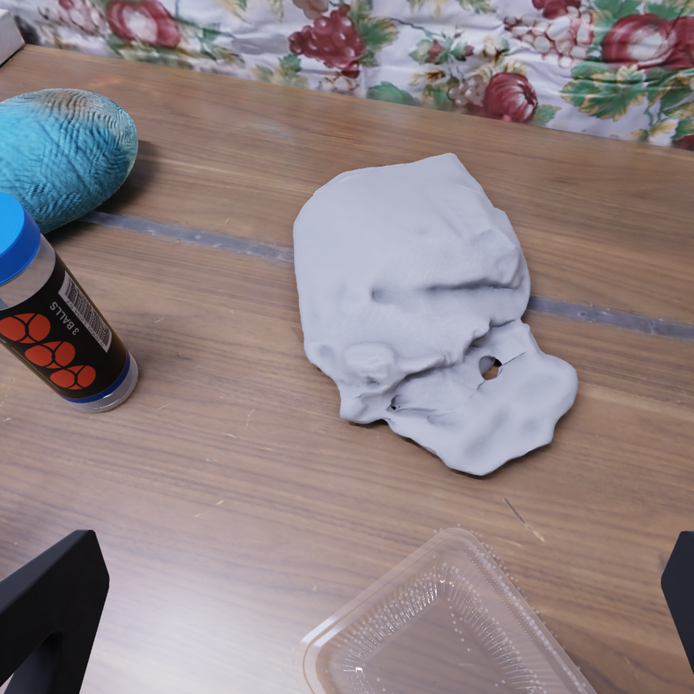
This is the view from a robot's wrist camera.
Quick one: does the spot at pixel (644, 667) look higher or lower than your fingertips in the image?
In the image, the spot at pixel (644, 667) appears lower than the fingertips.

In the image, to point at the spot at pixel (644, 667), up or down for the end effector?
In this camera frame, the fingers aim at the spot at pixel (644, 667) once they move down.

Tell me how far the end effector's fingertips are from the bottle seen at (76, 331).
The straight-line distance between the gripper tips and the bottle seen at (76, 331) is 32.3 cm.

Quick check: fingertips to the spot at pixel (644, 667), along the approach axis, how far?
The approach depth from the fingertips to the spot at pixel (644, 667) is about 13.3 cm.

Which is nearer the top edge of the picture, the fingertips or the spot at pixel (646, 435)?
The spot at pixel (646, 435) is nearer the top of the picture than the fingertips.

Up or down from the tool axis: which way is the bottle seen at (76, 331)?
In the gripper frame, pointing straight at the bottle seen at (76, 331) requires the gripper to move down.

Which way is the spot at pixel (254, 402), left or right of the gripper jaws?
In this image, the spot at pixel (254, 402) sits on the gripper's left.

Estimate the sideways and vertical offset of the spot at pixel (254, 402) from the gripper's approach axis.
The in-plane displacement from the gripper axis to the spot at pixel (254, 402) amounts to 8.4 cm to the left and 17.0 cm down.

